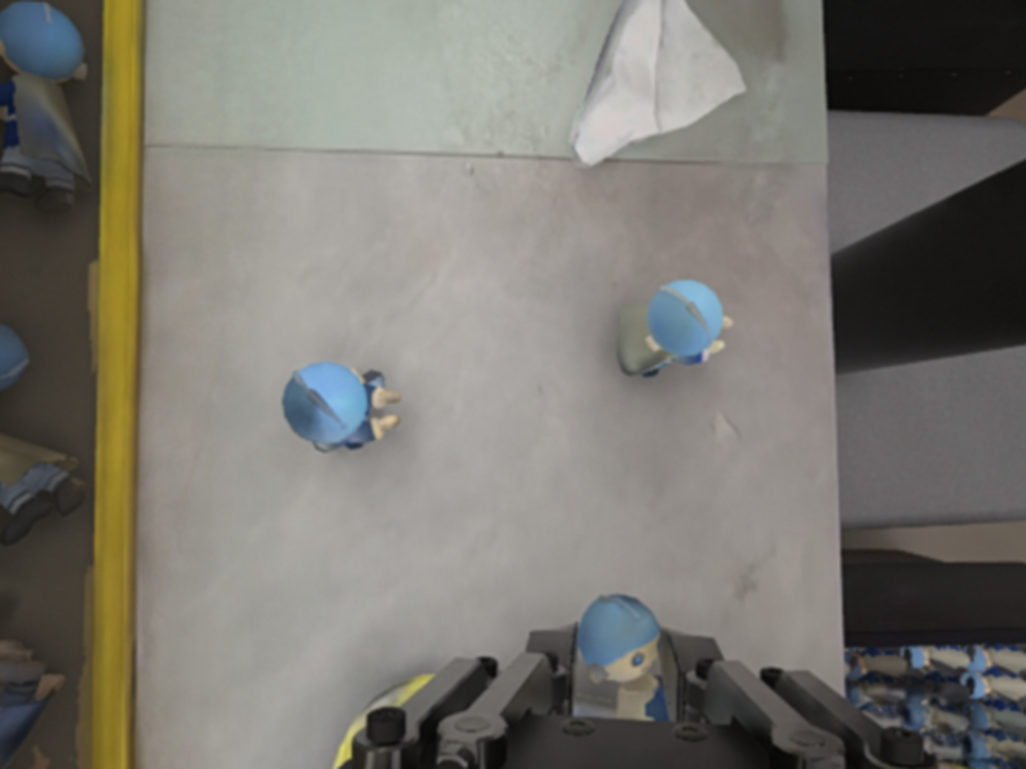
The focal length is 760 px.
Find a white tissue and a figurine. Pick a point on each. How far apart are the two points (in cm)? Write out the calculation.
White tissue: at (667, 62), depth ≈ 29.5 cm
Figurine: at (37, 43), depth ≈ 23.6 cm
Offset in the image plane ≈ 20.5 cm
Depth offset = 29.5 - 23.6 = 5.9 cm
Straight-line distance = √(offset in the image plane² + depth offset²) = √(20.5² + 5.9²) = 21.3 cm
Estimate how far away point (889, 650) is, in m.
0.688
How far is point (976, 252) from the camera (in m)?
0.520
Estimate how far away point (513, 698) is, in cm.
13.1
